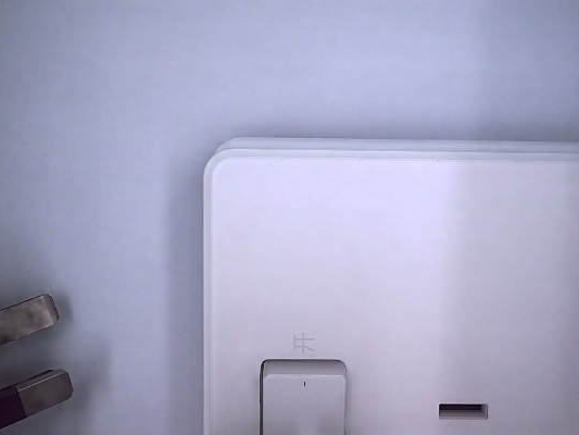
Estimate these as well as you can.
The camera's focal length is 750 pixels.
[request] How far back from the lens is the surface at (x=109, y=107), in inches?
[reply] Close to 5.6 in.
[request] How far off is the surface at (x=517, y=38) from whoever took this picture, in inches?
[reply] Roughly 5.6 in.
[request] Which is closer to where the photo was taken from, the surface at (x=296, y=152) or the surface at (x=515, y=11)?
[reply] Closer: the surface at (x=296, y=152)
